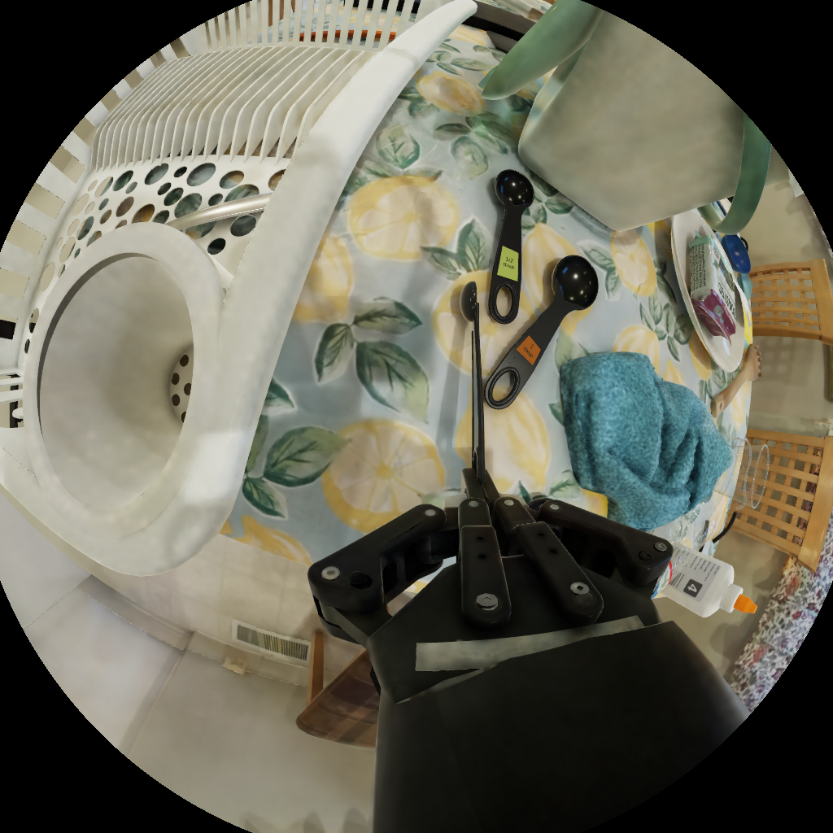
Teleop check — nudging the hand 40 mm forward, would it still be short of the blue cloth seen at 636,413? No.
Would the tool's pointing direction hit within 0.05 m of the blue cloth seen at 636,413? No.
